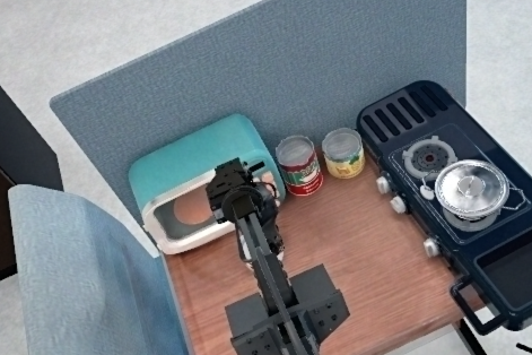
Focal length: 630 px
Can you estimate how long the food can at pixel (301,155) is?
Best guess, 10.3 cm.
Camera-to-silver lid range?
I'd estimate 88.1 cm.
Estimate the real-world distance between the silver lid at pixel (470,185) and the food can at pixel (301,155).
About 28.0 cm.
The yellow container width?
About 6.2 cm.
